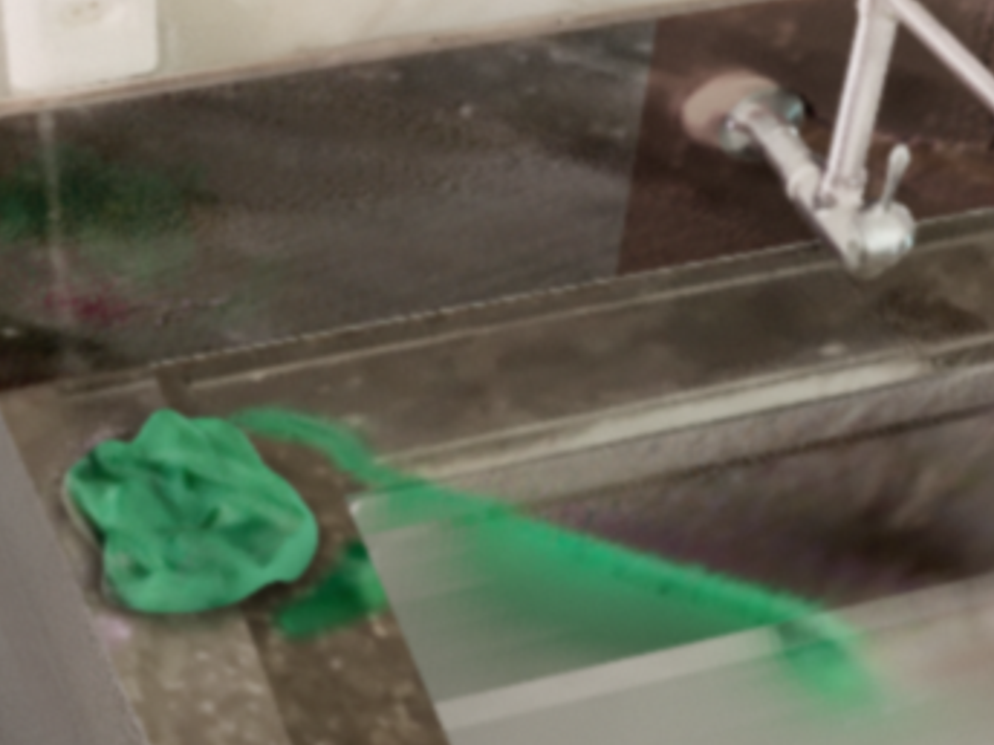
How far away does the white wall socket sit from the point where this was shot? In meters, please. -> Around 1.33 m.
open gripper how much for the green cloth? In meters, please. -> That'd be about 0.10 m.
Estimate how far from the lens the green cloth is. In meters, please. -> Close to 1.34 m.
